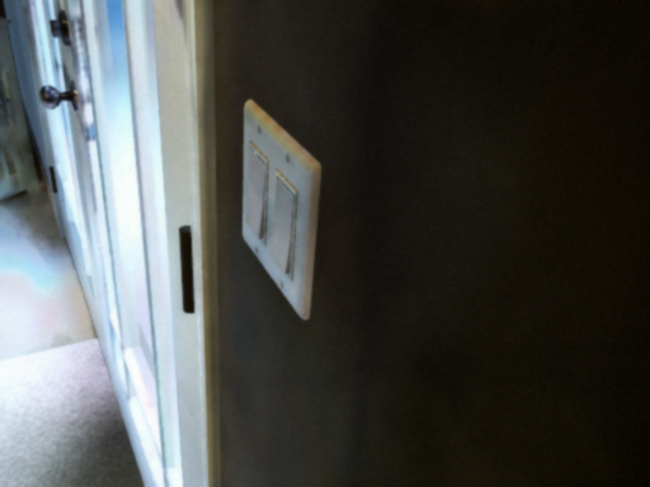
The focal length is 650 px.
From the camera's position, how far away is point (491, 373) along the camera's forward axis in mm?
264

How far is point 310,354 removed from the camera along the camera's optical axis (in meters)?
0.44

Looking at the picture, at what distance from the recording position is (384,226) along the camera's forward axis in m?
0.32

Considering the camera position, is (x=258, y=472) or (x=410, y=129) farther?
(x=258, y=472)

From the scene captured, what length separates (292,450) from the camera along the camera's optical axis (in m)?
0.51

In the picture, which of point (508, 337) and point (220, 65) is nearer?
point (508, 337)

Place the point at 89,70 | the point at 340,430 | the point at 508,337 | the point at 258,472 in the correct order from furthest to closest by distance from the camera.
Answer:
the point at 89,70
the point at 258,472
the point at 340,430
the point at 508,337

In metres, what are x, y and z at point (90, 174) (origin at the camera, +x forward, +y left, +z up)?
(1.383, 0.499, 0.147)

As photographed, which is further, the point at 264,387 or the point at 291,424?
the point at 264,387

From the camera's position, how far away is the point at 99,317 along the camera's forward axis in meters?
1.80

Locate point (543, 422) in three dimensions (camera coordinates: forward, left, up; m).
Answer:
(0.242, -0.082, -0.067)

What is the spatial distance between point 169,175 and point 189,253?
0.11 m

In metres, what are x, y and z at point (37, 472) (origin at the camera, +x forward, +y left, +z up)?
(1.610, 0.713, -0.568)

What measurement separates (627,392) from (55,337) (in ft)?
6.79

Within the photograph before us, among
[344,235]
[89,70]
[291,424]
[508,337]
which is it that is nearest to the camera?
[508,337]

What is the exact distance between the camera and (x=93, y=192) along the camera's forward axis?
1406mm

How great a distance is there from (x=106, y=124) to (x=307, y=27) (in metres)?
0.92

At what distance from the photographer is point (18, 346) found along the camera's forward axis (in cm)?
198.4

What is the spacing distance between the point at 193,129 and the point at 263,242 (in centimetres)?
13.7

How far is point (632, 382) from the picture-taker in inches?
7.94

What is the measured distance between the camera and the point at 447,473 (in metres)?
0.31

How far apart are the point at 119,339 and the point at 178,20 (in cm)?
103.3

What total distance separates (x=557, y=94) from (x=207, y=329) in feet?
1.61
